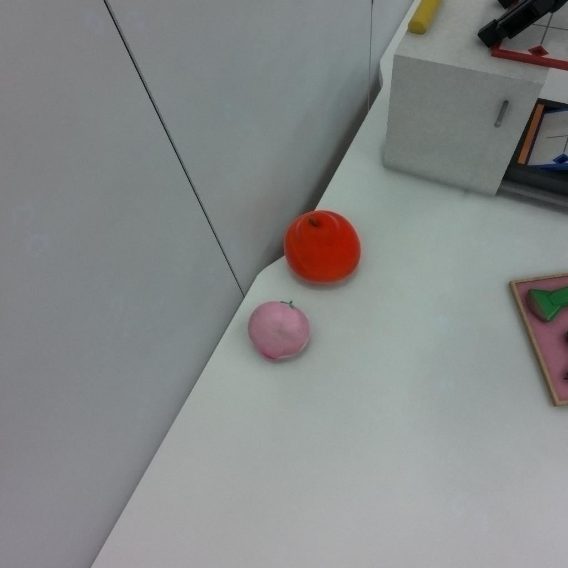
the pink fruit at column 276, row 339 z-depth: 19 in.
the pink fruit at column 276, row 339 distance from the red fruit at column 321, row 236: 5 in.
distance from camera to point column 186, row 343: 19 in.
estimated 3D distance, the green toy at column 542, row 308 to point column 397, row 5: 20 in.
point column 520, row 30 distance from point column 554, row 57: 2 in.
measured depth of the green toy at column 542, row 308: 20 in.
